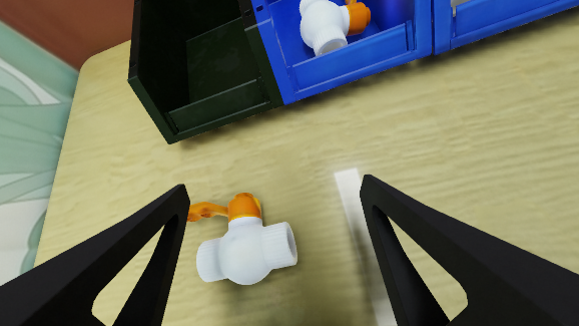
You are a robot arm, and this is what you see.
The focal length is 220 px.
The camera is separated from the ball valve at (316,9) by 19.6 centimetres.
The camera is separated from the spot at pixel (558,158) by 17.2 centimetres.
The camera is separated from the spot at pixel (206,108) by 19.4 centimetres.
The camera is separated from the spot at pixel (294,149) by 21.0 centimetres.
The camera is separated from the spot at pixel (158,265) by 9.1 centimetres.
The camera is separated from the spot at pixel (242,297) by 18.2 centimetres.
